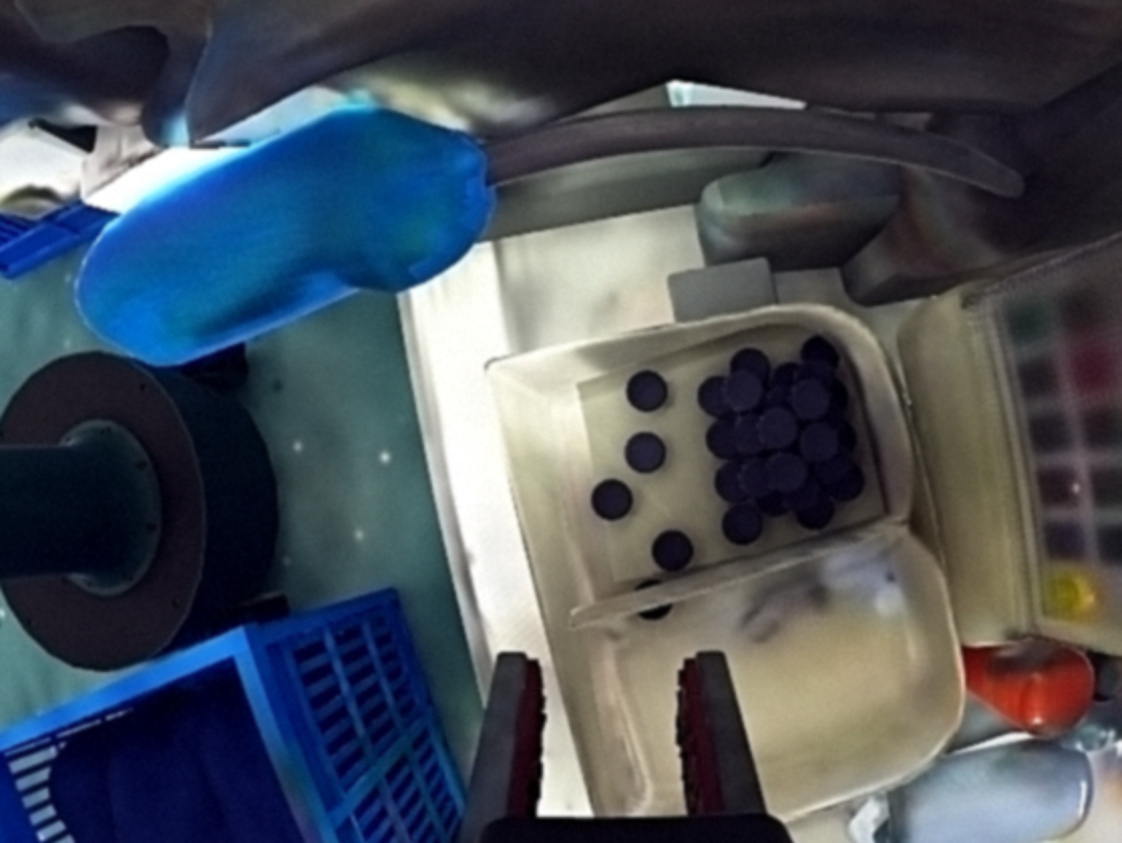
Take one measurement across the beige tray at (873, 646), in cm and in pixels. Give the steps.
Real span: about 13.6 cm
Edge pixels: (537, 595), (930, 497)
Apparent span = sqrt((930 - 537)^2 + (595 - 497)^2) = 405 px
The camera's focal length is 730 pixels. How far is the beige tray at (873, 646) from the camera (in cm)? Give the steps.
Distance from the camera = focal length * real span / apparent span = 730 * 13.6 / 405 = 24.5 cm
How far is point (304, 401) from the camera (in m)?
1.123
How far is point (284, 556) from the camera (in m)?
1.117
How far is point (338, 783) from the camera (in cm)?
69.8
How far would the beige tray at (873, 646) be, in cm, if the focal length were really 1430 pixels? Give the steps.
Distance from the camera = focal length * real span / apparent span = 1430 * 13.6 / 405 = 48.0 cm
